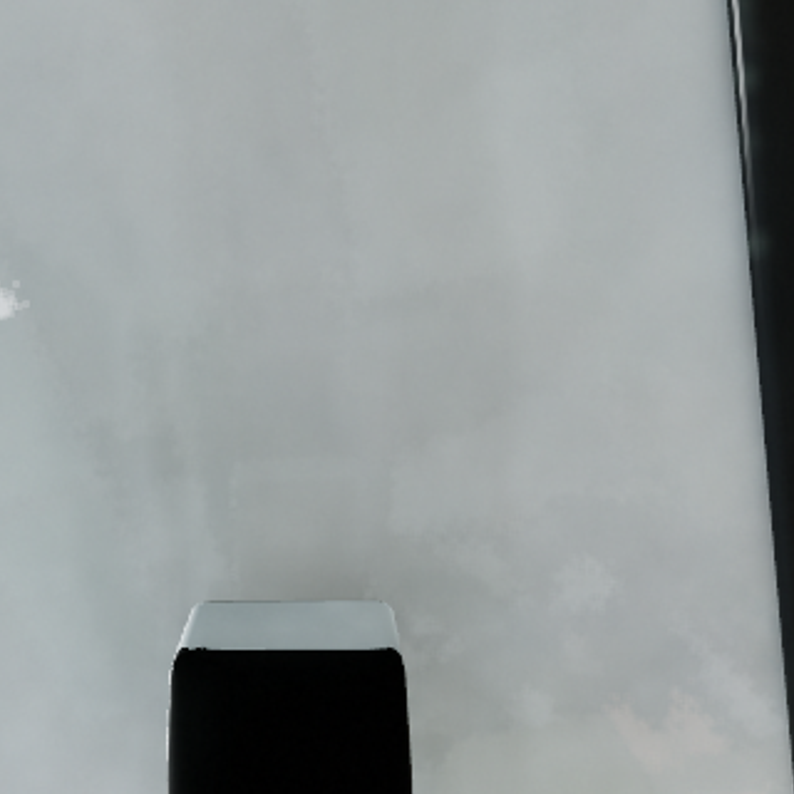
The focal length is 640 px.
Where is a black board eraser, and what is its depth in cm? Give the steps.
Location: (281, 780)
Edges: (166, 760), (411, 760)
Apparent span = 411 − 166 = 245 px
Physical span ≈ 5.2 cm
Depth = focal length × physical span ÷ apparent span = 640 × 5.2 ÷ 245 = 13.6 cm
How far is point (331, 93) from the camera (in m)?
0.158
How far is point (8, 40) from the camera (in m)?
0.154
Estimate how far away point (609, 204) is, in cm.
16.8
